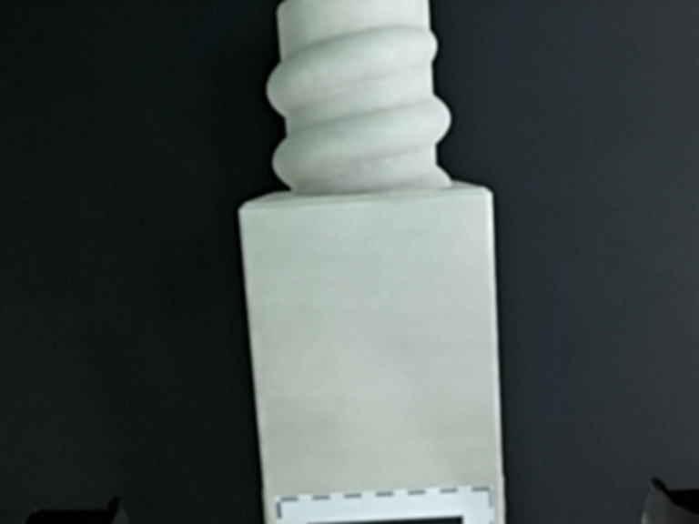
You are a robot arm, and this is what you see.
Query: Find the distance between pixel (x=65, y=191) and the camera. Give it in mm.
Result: 112
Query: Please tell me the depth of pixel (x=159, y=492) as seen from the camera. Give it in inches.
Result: 4.7
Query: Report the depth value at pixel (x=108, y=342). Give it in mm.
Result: 116
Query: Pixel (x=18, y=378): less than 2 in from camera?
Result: no
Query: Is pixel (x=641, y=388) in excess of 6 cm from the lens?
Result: yes
